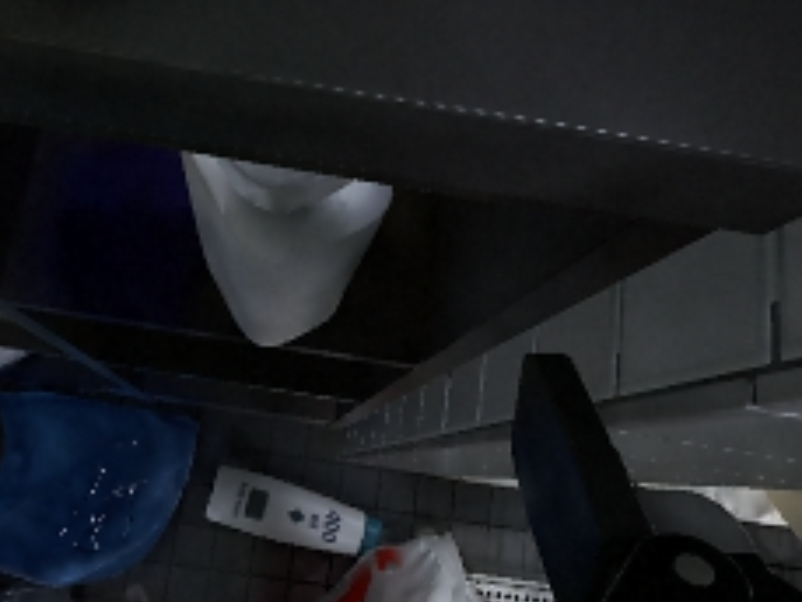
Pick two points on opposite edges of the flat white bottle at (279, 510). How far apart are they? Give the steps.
True span ≈ 21.8 cm
Edges: (214, 489), (378, 544)
Span in pixels = sqrt((378 - 214)^2 + (544 - 489)^2) = 173 px
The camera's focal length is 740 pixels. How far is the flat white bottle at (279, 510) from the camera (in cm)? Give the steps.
Depth = focal length * true span / span in pixels = 740 * 21.8 / 173 = 93.2 cm
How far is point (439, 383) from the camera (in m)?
0.474
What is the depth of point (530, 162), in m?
0.145
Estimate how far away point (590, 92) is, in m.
0.133
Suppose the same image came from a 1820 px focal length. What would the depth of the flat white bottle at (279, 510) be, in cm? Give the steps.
Depth = focal length * true span / span in pixels = 1820 * 21.8 / 173 = 229.3 cm
